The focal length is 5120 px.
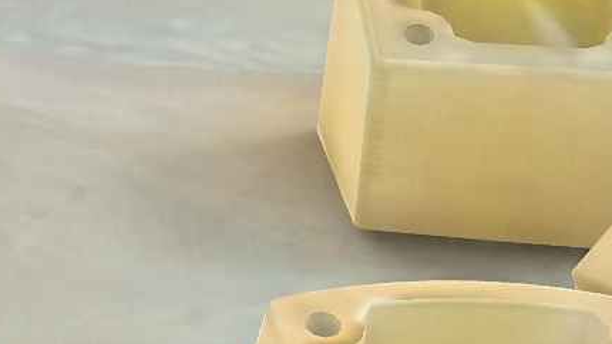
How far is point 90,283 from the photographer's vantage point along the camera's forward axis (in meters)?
0.506

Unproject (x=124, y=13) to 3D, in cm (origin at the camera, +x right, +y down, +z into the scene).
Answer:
(-2.0, -1.8, 57.5)

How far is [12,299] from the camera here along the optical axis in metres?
0.501

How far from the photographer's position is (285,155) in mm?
541

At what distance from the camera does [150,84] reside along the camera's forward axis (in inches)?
21.88

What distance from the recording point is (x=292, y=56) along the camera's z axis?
1.863ft

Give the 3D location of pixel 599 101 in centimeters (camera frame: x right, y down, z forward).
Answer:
(2.9, -0.7, 50.6)

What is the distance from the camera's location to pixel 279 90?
558 millimetres

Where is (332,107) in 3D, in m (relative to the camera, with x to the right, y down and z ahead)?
(0.003, -0.007, 0.535)

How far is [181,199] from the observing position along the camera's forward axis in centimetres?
52.7

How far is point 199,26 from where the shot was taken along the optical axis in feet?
1.881

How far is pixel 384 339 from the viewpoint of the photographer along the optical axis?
427 mm
